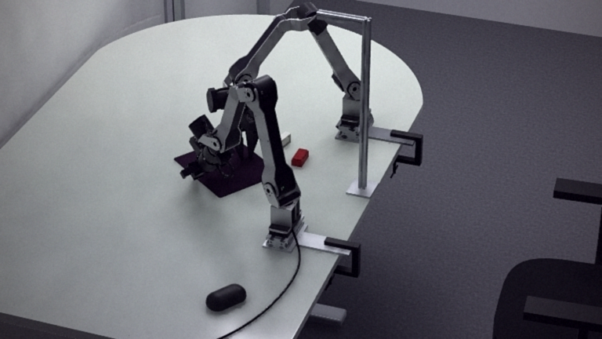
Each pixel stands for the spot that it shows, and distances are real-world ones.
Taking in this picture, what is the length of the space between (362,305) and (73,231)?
4.181 feet

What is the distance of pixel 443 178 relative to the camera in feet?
18.473

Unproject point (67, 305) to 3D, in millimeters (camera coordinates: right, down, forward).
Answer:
(-576, 335, 3749)

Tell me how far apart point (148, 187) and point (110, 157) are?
203mm

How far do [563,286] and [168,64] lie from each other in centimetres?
143.8

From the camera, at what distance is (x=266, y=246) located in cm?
395.4

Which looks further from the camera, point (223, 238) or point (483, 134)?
point (483, 134)

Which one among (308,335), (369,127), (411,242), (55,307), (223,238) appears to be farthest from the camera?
(411,242)

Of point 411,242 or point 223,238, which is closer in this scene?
point 223,238

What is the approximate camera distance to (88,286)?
150.21 inches

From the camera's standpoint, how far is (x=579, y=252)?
5.231 meters

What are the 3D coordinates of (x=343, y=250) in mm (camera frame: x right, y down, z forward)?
(110, 210, 3936)

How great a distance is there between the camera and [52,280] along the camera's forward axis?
383.8cm

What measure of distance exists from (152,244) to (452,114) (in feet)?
7.604

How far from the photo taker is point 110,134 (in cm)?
444.7

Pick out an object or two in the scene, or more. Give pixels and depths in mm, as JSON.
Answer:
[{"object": "mouse", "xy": [237, 293], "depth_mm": 3742}]

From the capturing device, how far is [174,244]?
156.42 inches

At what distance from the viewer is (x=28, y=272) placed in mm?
3866
